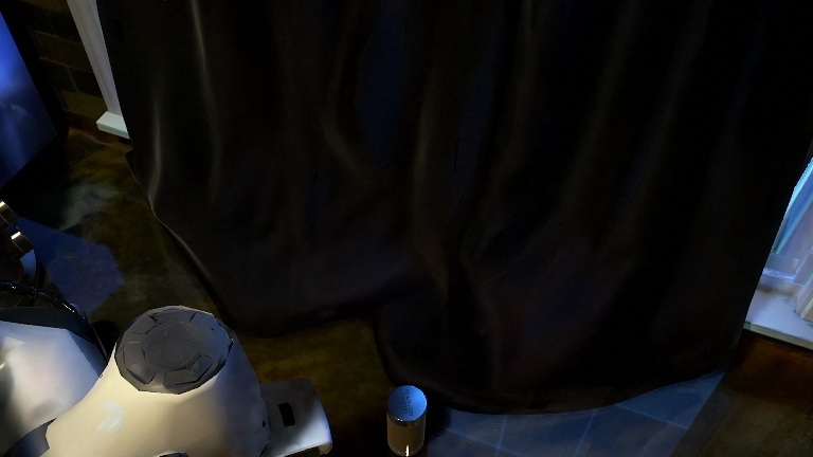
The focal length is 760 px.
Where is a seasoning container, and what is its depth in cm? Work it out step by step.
Location: (413, 436)
Edges: (387, 435), (424, 436)
Size in pixels = sqrt((424 - 387)**2 + (436 - 435)**2) = 37 px
True size ~ 4.1 cm
Depth = focal length * true size / size in pixels = 760 * 4.1 / 37 = 84.2 cm
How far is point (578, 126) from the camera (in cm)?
81.3
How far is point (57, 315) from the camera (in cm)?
54.7
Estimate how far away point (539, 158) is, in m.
0.832
